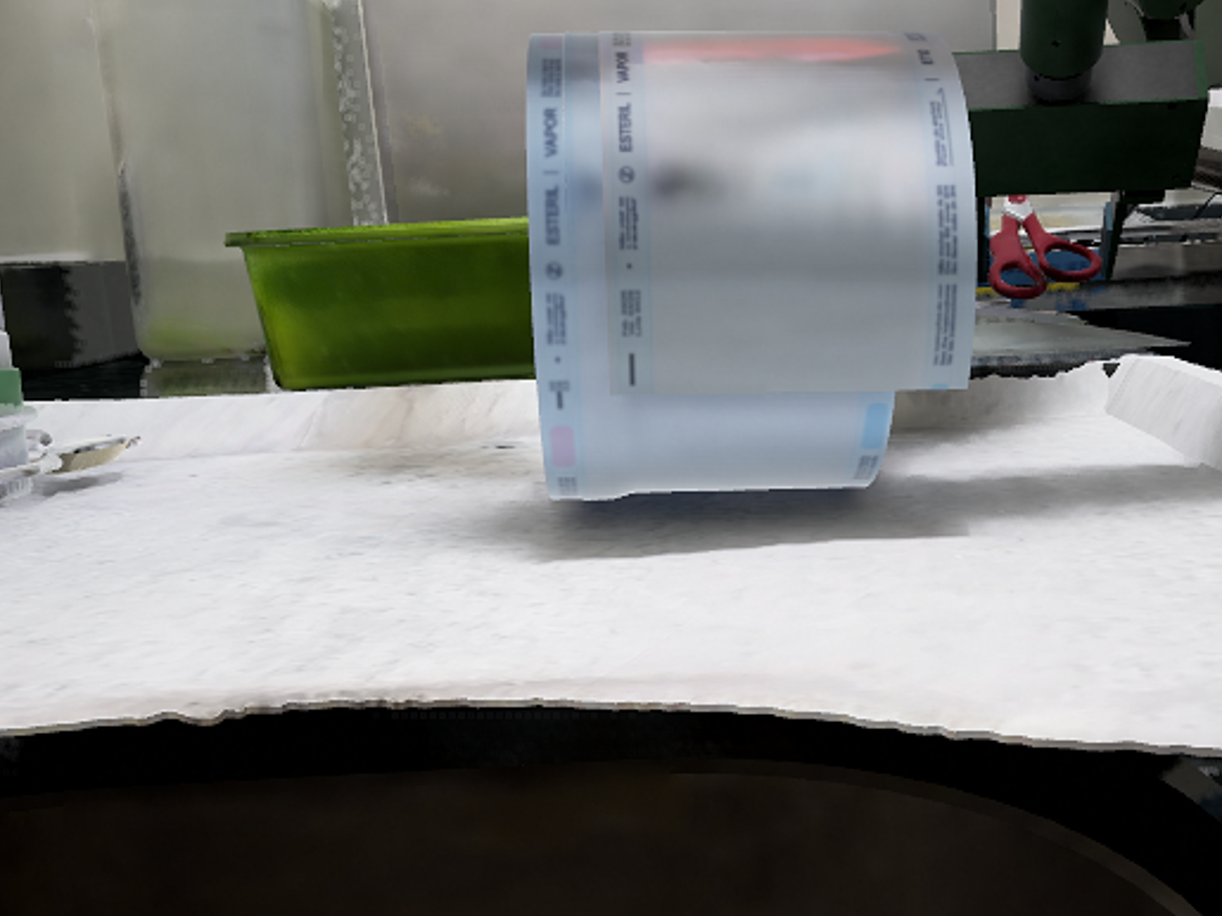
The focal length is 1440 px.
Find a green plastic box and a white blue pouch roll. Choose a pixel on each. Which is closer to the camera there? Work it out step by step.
Green plastic box: at (352, 321), depth ≈ 64.7 cm
White blue pouch roll: at (760, 345), depth ≈ 36.9 cm
Depths: 36.9 < 64.7
Answer: white blue pouch roll
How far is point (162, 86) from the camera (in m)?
0.857
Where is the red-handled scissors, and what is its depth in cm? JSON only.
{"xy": [1016, 212], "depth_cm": 96.0}
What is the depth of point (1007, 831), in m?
0.261
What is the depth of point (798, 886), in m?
0.290
